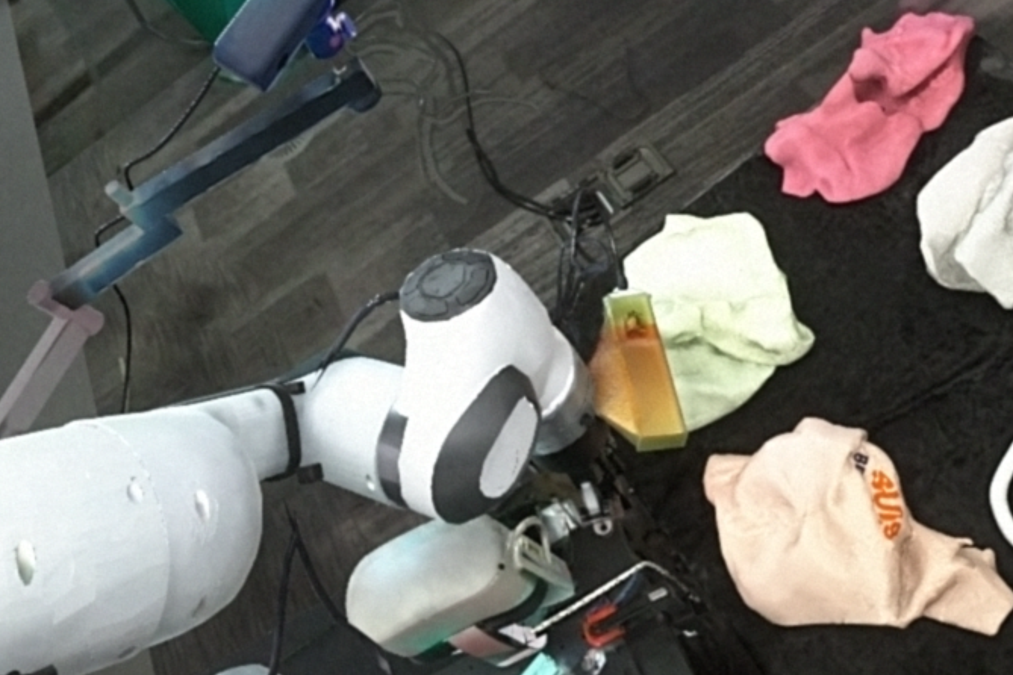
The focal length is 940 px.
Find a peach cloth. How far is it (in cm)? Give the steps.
Location: (791, 562)
Opposite edges: (855, 623), (865, 431)
Size in pixels = sqrt((865 - 855)**2 + (623 - 431)**2) = 192 px
Real size ~ 17.0 cm
Distance = focal length * real size / size in pixels = 940 * 17.0 / 192 = 83.2 cm
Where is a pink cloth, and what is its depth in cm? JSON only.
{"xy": [872, 149], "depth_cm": 101.5}
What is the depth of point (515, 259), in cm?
228.7
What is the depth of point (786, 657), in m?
0.85
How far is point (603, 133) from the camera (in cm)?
234.4
